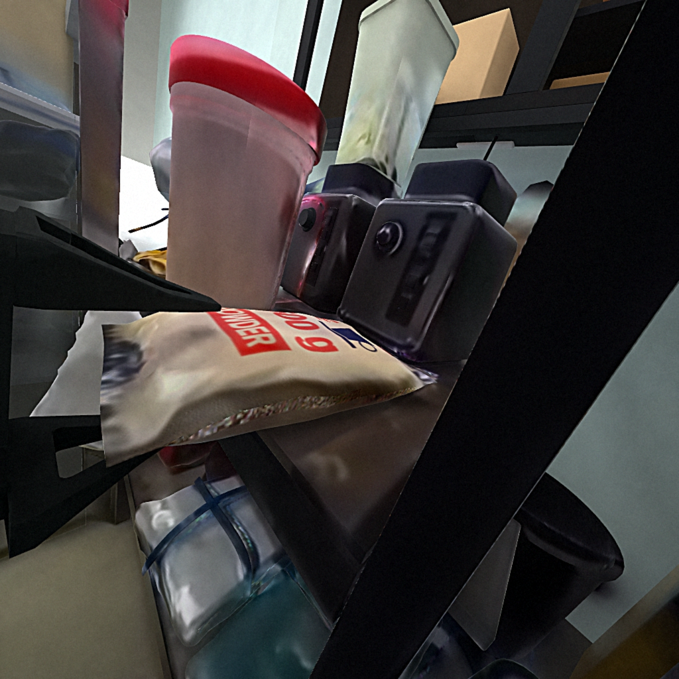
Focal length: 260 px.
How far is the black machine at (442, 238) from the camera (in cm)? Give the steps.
Actual size ~ 26.1 cm
Opposite edges: (394, 355), (475, 159)
Size in pixels = sqrt((475 - 394)**2 + (355 - 159)**2) = 212 px
Distance from the camera = focal length * actual size / size in pixels = 260 * 26.1 / 212 = 32.0 cm
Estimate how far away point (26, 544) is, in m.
0.10
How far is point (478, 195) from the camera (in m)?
0.32
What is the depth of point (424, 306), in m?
0.32
